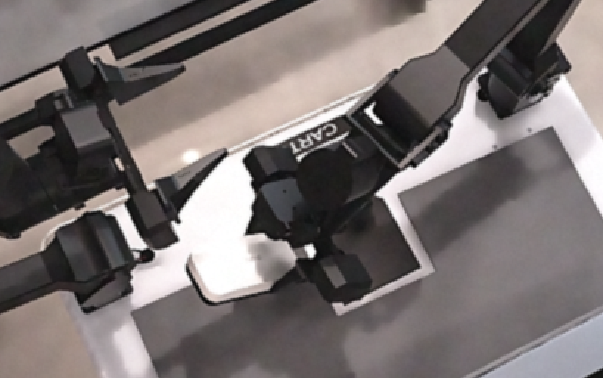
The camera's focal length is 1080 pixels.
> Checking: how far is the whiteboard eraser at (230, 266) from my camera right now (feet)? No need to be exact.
4 feet.
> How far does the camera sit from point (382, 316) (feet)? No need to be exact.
4 feet.
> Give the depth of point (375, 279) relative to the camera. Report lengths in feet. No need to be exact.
4 feet.
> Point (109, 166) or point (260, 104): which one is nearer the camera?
Point (109, 166).
